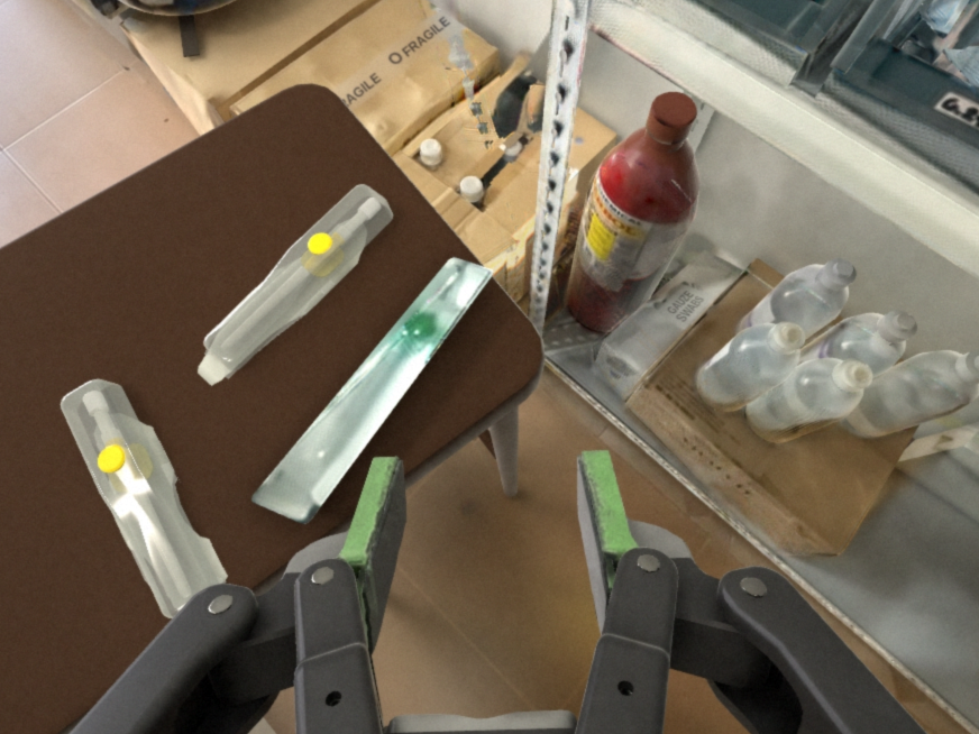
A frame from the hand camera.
**how far to strafe and how far to raise or lower to aim at the white packet at (x=144, y=525)
I need it in m.**
Left: 0.152m, then down: 0.067m.

**how far to strafe and how far to raise or lower to aim at the surface at (x=316, y=301)
I need it in m.**
Left: 0.092m, then up: 0.007m.

**In a straight line, how far is the packet at (x=403, y=364) from the fingertips (m)?**
0.102m.

**Along the approach direction, how far must the gripper still advance to reach the white packet at (x=144, y=525) (m)?**
0.055m.

